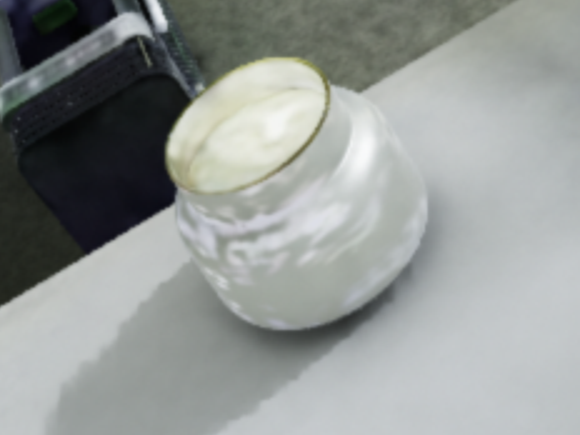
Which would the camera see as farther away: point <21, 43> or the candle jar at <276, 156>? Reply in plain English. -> Point <21, 43>.
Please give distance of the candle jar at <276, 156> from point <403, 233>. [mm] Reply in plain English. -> Best guess: 48mm.
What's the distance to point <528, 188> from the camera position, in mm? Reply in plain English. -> About 523mm from the camera.
